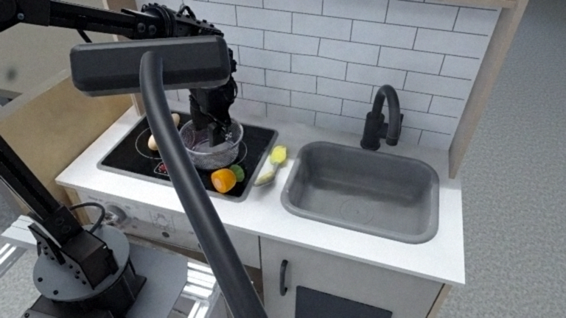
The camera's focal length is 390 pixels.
please estimate depth for the orange toy food at (219, 181) Answer: 24.2 in.
closer to camera: pixel (346, 279) or pixel (190, 193)? Answer: Pixel (190, 193).
What's the camera depth reading for pixel (536, 263)? Answer: 52.1 in.
So how far away from us is pixel (161, 10) in this picture? Answer: 15.8 in.
